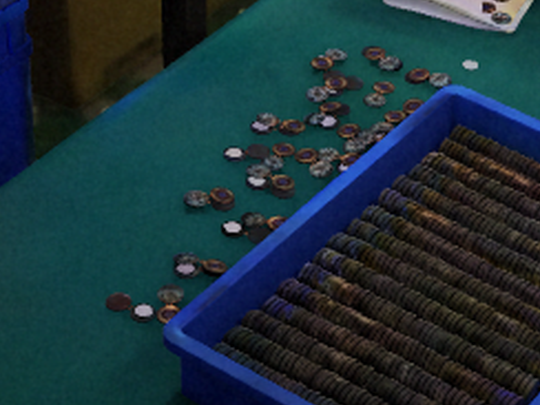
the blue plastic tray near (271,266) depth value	159 cm
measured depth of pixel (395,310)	156 cm
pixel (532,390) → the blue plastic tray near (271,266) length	26 cm
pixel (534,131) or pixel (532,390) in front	pixel (532,390)
